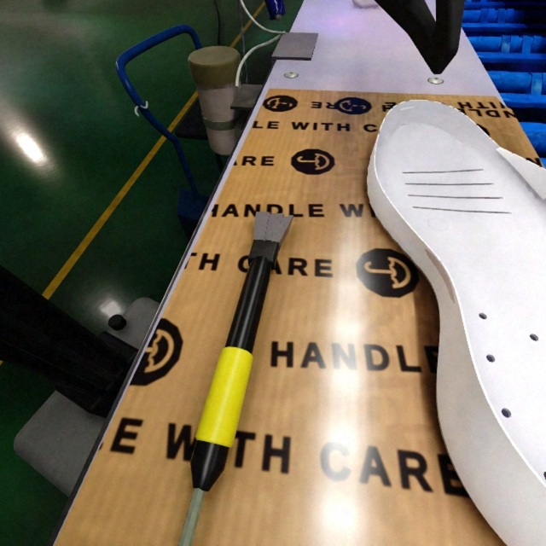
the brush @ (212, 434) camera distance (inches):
4
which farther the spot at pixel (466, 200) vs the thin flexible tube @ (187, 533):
spot at pixel (466, 200)
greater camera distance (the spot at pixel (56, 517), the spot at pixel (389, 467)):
spot at pixel (56, 517)
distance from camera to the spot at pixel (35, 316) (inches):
18
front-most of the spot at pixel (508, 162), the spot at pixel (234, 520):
spot at pixel (234, 520)
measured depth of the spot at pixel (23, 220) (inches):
55
